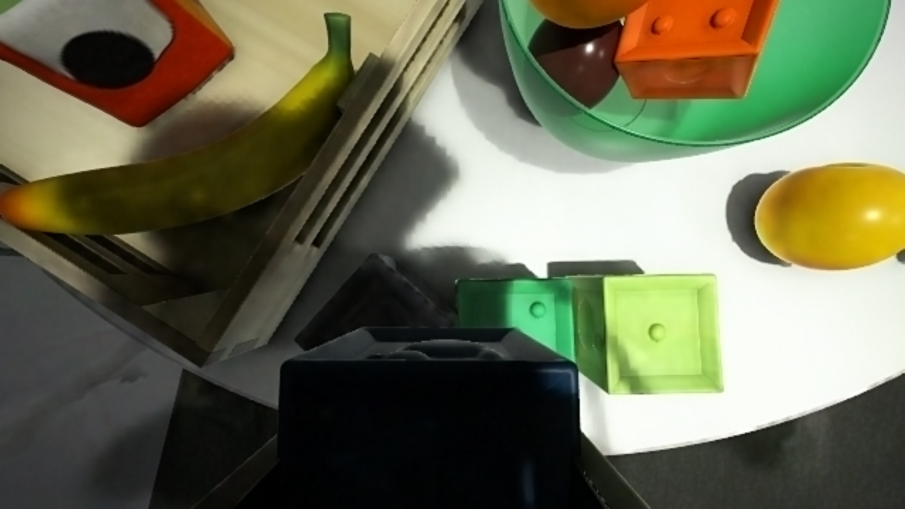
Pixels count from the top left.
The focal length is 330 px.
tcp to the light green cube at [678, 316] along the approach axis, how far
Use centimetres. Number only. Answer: 7.7
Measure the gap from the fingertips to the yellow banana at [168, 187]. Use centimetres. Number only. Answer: 18.5
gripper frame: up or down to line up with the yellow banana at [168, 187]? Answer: up
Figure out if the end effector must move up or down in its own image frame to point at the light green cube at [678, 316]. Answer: up
